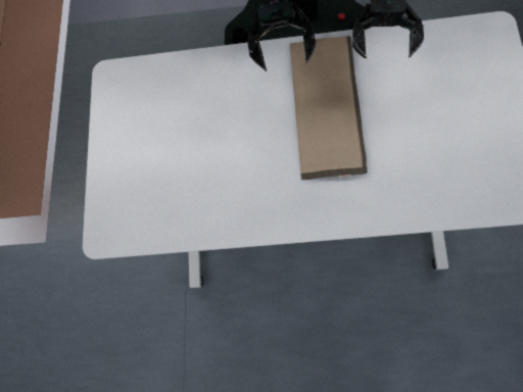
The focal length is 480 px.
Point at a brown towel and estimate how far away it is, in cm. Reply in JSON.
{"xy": [321, 113], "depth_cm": 126.3}
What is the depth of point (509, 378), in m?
1.754
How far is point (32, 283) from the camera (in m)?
2.068
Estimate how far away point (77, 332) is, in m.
1.985
